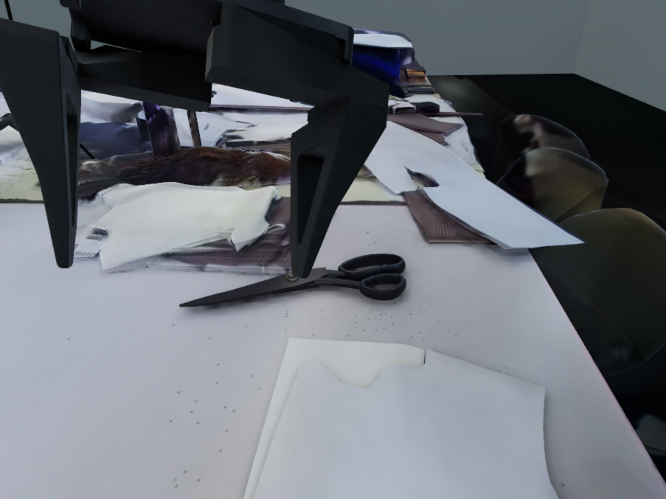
Distance of the cream cloth seen at column 189, row 211 relative to the black scissors seen at column 271, row 287? Round it.

approx. 8 in

Distance of the brown fur seen at column 262, row 169 relative to pixel column 204, row 438? Round it.

approx. 23 in

Distance of pixel column 95, row 72 relative to pixel column 234, row 7? Round it.

approx. 3 in

Distance of pixel column 287, row 342 relative to pixel column 40, row 235? Round it.

approx. 19 in

Distance of pixel column 664, row 268 relative to pixel column 365, row 454? Round it.

approx. 69 in

What's the camera depth reading for the black scissors seen at column 271, row 287? Round it.

approx. 21 in

